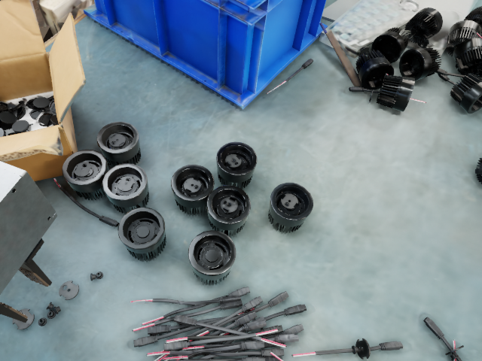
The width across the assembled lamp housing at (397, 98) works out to 5cm.
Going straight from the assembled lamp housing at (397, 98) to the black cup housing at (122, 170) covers 48cm.
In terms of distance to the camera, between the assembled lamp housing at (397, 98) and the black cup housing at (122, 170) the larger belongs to the assembled lamp housing.
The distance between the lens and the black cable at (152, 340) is 46cm.
